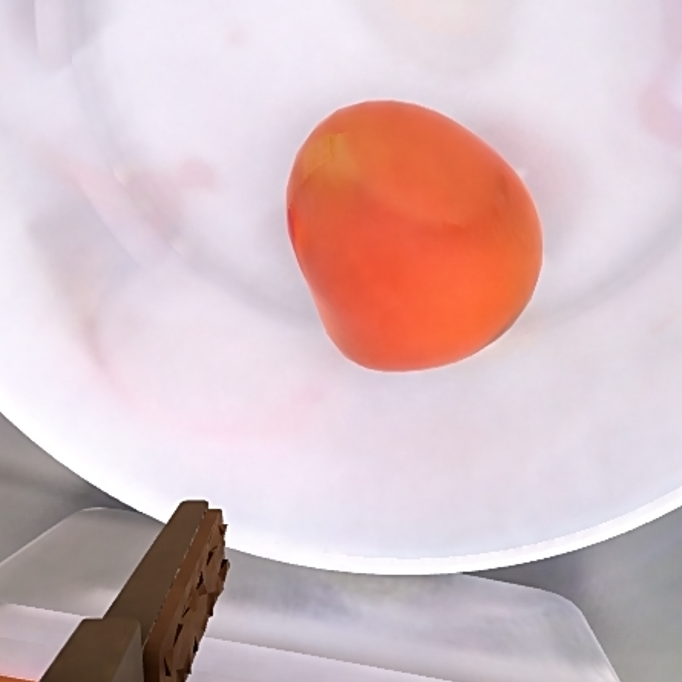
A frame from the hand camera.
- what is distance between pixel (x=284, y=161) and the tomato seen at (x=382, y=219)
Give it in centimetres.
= 6.3
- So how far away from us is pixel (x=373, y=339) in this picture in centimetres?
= 22.9
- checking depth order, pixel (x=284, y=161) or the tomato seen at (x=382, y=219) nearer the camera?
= tomato seen at (x=382, y=219)
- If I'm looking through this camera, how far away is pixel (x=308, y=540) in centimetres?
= 22.9
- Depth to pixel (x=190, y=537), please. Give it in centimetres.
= 16.8
